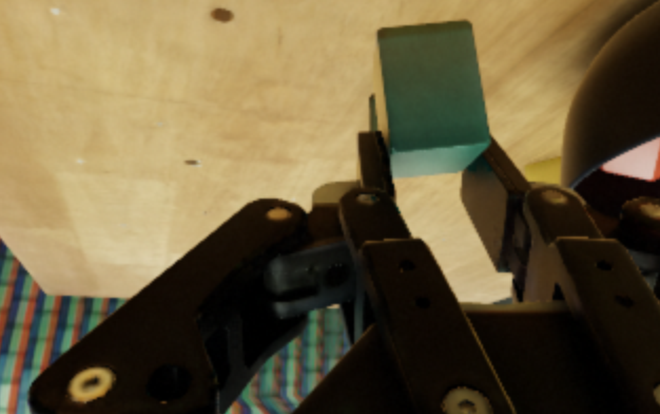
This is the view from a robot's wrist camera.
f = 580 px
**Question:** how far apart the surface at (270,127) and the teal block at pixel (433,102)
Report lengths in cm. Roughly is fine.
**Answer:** 19

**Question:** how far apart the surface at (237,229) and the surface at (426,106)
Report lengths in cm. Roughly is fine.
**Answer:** 6

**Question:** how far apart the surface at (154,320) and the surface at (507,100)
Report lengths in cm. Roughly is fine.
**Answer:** 24

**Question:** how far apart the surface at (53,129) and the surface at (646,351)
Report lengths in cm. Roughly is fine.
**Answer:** 32

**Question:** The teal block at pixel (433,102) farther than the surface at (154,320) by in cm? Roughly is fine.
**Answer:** 5

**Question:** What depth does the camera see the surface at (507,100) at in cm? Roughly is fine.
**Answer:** 29

